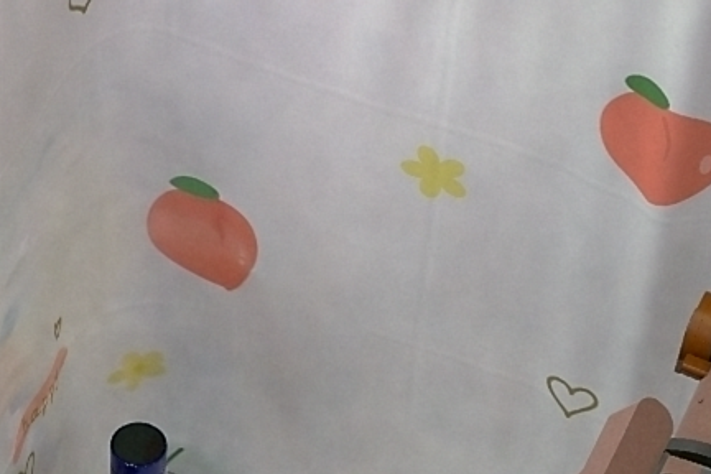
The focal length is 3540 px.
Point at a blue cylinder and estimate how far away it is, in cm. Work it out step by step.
Position in the image: (129, 443)
Opposite edges: (110, 451), (167, 451)
Span in the image = 167 - 110 = 57 px
Physical span: about 6.4 cm
Distance from the camera = focal length * physical span / span in the image = 3540 * 6.4 / 57 = 397.5 cm
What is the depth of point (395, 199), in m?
3.675
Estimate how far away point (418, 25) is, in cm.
348.5
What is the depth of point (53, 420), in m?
3.915
